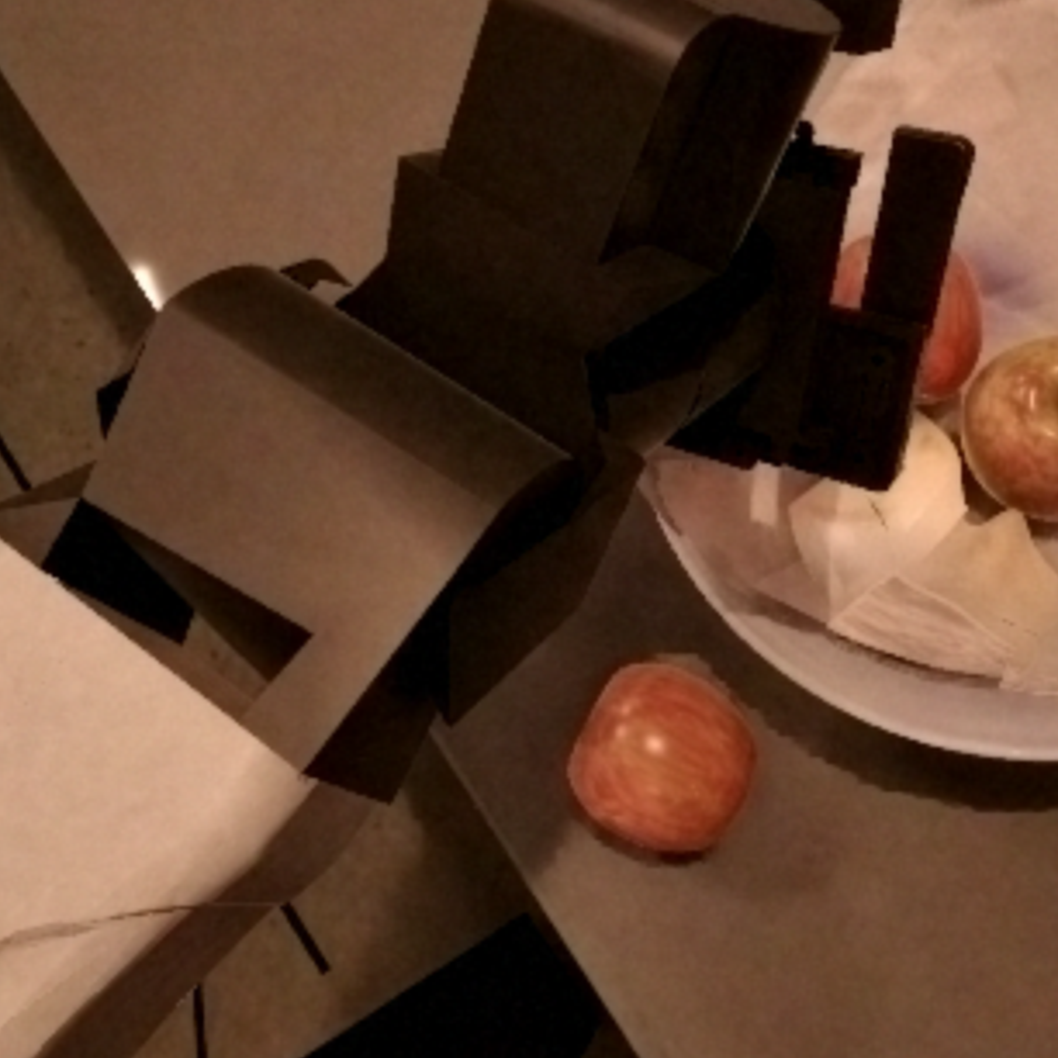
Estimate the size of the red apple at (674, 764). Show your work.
Actual size ≈ 7.3 cm
Edge pixels: (587, 720), (746, 800)
Size in the image = √((746 - 587)² + (800 - 720)²) = 178 px
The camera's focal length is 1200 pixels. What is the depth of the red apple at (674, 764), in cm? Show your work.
Distance = focal length · actual size / size in the image = 1200 · 7.3 / 178 = 49.2 cm
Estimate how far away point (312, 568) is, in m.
0.178
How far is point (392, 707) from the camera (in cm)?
19.1
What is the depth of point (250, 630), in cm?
18.4
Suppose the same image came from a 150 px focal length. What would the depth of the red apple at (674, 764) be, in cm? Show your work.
Distance = focal length · actual size / size in the image = 150 · 7.3 / 178 = 6.2 cm
